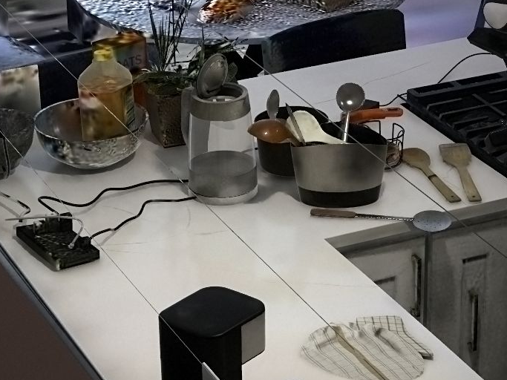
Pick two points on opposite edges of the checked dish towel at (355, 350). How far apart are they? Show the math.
Real span ~ 22.4 cm
Opposite edges: (307, 343), (423, 360)
Span in the image = sqrt((423 - 307)**2 + (360 - 343)**2) = 117 px
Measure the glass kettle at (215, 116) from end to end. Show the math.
Real span ~ 31.3 cm
Opposite edges: (209, 57), (224, 197)
Span in the image = sqrt((224 - 209)**2 + (197 - 57)**2) = 141 px
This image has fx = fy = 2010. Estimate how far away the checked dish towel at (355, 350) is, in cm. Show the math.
Depth = focal length * real span / span in the image = 2010 * 22.4 / 117 = 384.8 cm
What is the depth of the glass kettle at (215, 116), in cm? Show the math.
Depth = focal length * real span / span in the image = 2010 * 31.3 / 141 = 446.2 cm
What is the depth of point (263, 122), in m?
4.32
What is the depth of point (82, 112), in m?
4.67
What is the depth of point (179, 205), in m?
4.48
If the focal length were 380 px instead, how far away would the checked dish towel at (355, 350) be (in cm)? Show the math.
Depth = focal length * real span / span in the image = 380 * 22.4 / 117 = 72.8 cm
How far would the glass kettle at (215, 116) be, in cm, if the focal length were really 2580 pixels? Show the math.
Depth = focal length * real span / span in the image = 2580 * 31.3 / 141 = 572.7 cm
